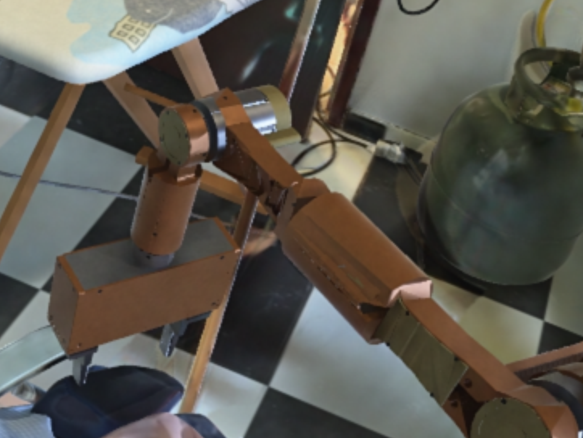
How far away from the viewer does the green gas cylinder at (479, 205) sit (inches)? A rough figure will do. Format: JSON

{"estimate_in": 71}

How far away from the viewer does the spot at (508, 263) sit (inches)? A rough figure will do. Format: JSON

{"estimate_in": 73}

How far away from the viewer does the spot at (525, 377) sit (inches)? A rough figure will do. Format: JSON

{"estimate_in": 25}

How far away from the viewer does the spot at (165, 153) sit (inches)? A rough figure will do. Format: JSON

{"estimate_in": 30}

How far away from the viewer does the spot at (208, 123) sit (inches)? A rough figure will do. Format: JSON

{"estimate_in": 29}

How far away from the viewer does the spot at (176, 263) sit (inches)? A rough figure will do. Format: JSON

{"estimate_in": 32}

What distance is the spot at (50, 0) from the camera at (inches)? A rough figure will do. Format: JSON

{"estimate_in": 35}

